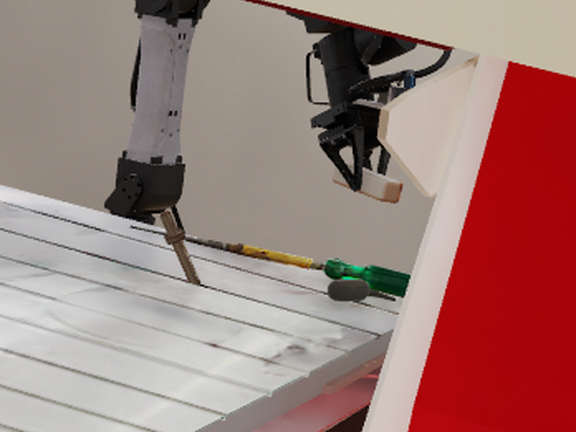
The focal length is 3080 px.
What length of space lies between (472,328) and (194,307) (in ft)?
1.075

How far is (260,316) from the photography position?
3.366m

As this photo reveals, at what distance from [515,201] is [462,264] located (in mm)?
86

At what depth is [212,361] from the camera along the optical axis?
314.0 centimetres

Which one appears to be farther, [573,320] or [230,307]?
[230,307]

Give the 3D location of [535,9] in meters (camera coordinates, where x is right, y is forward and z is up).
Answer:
(0.246, 3.067, 0.206)

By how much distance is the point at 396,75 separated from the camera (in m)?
3.814

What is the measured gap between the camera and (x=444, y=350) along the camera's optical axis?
3.213 metres

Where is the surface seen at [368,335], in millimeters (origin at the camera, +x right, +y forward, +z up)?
(88, 3381, -131)

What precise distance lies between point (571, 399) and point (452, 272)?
18.4 centimetres

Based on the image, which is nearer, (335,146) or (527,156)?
(527,156)

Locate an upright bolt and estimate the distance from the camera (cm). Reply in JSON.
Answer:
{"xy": [184, 259], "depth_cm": 344.6}

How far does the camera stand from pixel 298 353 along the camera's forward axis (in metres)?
3.242

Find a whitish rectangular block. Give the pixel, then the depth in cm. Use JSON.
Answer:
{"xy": [388, 192], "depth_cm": 381.6}

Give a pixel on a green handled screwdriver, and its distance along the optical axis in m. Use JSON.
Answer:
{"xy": [381, 278], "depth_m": 3.563}

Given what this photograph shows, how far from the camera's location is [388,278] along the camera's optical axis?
3.560 meters

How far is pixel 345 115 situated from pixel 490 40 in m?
0.766

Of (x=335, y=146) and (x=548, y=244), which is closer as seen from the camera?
(x=548, y=244)

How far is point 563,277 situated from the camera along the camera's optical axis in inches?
125.50

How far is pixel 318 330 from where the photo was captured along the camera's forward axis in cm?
335.9
